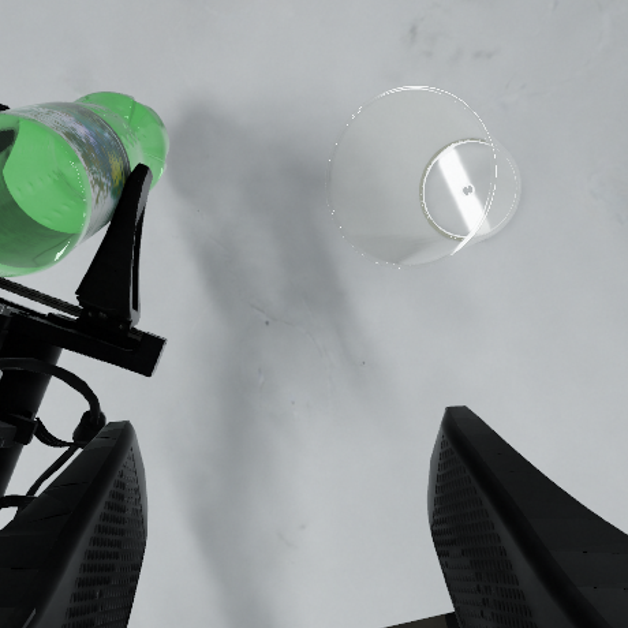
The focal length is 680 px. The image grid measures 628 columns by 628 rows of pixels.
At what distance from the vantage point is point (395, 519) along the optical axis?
1.351 ft

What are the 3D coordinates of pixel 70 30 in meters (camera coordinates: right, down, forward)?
(-0.174, -0.202, 0.492)

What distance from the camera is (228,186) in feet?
1.45

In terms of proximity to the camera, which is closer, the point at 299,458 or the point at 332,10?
the point at 332,10

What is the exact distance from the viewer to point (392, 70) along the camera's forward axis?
1.257 feet

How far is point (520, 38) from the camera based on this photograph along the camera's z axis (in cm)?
35.0

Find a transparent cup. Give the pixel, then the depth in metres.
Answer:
[448,175], 0.372 metres

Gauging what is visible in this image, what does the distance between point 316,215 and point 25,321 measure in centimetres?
18.6

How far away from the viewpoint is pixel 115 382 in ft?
1.67

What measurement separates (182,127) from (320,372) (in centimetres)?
18.6

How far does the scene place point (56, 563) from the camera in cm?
7.6

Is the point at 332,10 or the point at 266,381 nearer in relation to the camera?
the point at 332,10

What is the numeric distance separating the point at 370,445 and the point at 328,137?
18.6 centimetres

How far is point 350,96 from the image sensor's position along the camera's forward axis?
39.7 cm

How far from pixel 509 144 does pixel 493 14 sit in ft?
0.22

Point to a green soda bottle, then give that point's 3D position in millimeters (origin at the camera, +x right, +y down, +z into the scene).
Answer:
[8,193], at (-101, -40, 228)

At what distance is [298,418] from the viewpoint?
43.7 cm

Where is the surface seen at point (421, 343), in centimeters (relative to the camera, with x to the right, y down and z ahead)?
(6.1, 1.7, 39.2)

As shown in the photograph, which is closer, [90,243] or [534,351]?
[534,351]
